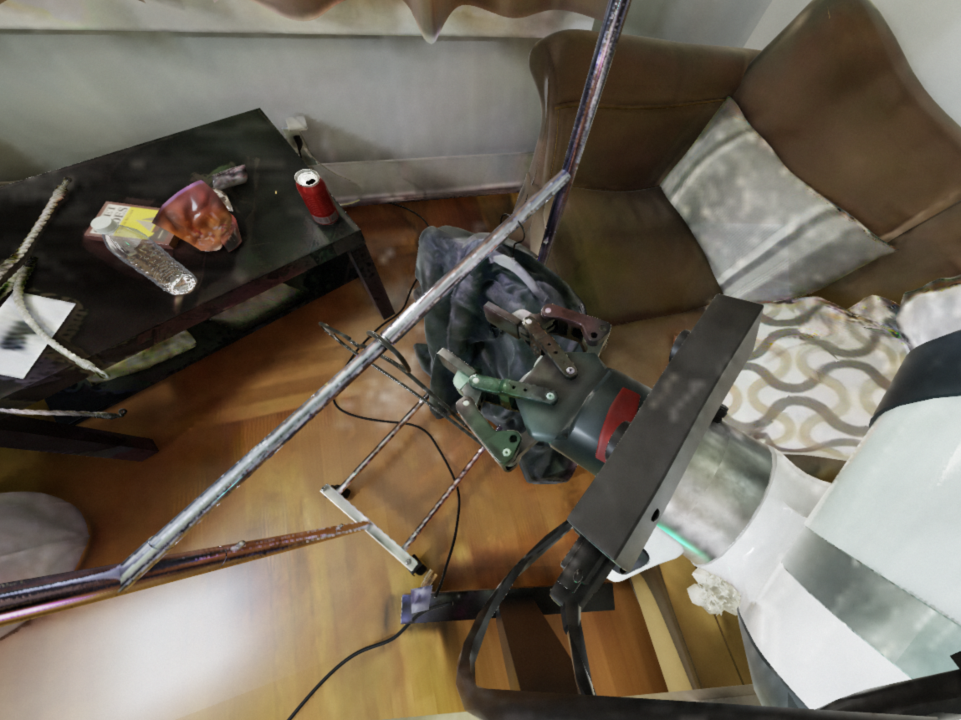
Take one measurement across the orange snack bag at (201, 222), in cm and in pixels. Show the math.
Real span ≈ 13.4 cm
Edges: (189, 244), (217, 195)
Span in pixels = √((217 − 189)² + (244 − 195)²) = 56 px
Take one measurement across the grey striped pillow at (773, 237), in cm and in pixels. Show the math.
Real span ≈ 58.8 cm
Edges: (683, 156), (827, 286)
Span in pixels = √((827 − 683)² + (286 − 156)²) = 194 px
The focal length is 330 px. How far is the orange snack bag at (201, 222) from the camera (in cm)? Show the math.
Distance from the camera = focal length × real span / span in pixels = 330 × 13.4 / 56 = 79.0 cm
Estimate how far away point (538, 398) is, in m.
0.236
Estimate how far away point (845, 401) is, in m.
0.705
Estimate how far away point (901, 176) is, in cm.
82.0
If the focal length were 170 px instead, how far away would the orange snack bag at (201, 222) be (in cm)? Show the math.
Distance from the camera = focal length × real span / span in pixels = 170 × 13.4 / 56 = 40.7 cm
